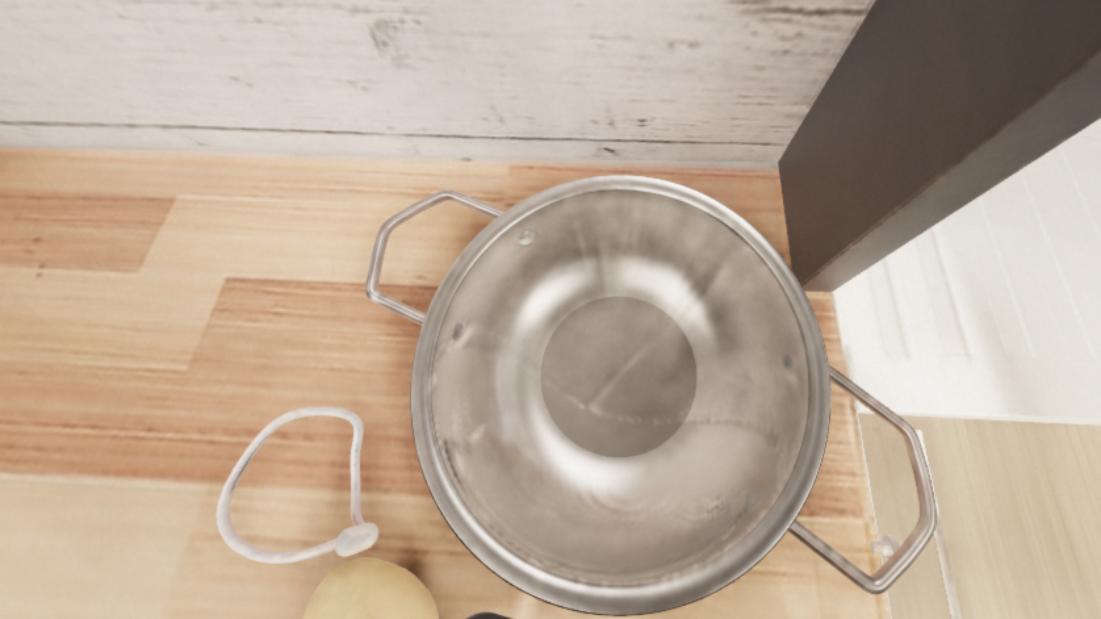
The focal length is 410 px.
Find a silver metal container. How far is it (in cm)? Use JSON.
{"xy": [607, 390], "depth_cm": 12.3}
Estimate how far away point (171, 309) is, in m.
0.14
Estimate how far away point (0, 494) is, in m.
0.12
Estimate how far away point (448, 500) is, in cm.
8.7
